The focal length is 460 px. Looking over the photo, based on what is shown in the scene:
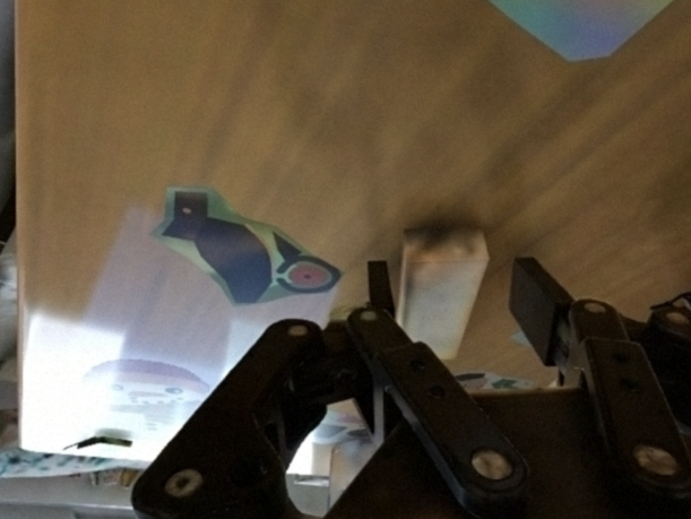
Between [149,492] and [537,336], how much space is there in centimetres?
11.4

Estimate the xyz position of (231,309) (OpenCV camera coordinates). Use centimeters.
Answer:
(-4.8, 2.1, 19.4)

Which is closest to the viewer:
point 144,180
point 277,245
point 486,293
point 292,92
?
point 292,92

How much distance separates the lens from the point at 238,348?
0.22 meters

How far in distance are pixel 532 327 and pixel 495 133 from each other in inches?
2.47

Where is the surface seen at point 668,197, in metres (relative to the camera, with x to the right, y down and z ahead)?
(0.104, -0.020, 0.143)

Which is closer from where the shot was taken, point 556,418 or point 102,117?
point 556,418

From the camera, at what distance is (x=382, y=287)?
0.457ft

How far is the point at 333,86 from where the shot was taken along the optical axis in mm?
112

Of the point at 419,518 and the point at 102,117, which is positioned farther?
the point at 102,117

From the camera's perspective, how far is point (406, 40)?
0.10 metres

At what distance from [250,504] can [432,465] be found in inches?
1.19

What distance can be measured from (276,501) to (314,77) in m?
0.09

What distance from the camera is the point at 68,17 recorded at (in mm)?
100

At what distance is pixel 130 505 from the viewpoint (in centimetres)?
145.1

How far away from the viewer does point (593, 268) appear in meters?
0.17

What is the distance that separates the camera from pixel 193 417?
3.45 inches

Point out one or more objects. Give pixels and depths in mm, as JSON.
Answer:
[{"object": "bent dark strip", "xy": [108, 444], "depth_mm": 324}, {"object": "whitish block", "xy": [433, 274], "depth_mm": 150}]
